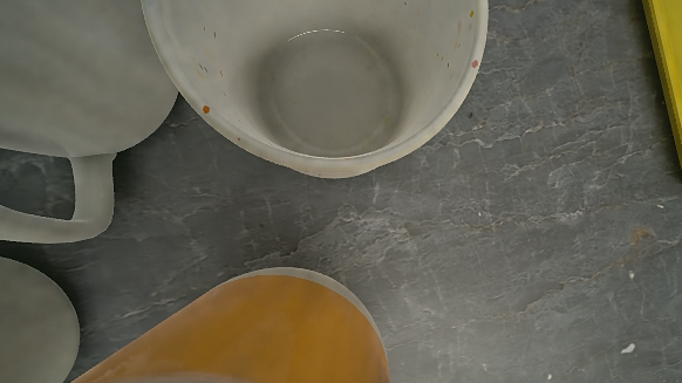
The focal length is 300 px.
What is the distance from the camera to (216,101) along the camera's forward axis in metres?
0.094

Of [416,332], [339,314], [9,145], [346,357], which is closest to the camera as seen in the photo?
[346,357]

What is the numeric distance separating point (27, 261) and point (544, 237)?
0.972 feet

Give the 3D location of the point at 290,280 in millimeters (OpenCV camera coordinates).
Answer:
(-17, 32, 109)

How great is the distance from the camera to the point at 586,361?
0.181m

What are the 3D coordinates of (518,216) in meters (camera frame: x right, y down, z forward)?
(0.118, 0.017, 0.182)

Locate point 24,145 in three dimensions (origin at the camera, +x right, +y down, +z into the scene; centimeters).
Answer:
(-11.8, -1.6, 13.7)

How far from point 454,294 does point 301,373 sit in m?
0.149

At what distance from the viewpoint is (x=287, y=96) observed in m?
0.172

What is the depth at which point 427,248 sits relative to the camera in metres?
0.181

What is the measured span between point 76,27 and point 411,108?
12.5cm

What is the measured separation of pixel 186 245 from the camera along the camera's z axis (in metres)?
0.181

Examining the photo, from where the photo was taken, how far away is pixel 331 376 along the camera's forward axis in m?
0.064

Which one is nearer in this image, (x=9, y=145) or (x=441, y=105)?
(x=441, y=105)

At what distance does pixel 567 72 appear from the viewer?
7.17 inches

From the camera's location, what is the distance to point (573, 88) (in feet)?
0.597

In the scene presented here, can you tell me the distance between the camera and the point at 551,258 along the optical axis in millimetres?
181

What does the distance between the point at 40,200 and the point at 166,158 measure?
0.211 ft

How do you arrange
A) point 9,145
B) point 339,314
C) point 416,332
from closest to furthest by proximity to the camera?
point 339,314 → point 9,145 → point 416,332

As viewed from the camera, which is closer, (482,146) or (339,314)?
(339,314)

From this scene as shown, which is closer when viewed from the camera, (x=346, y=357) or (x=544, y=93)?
(x=346, y=357)

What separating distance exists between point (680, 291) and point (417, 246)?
0.669 feet
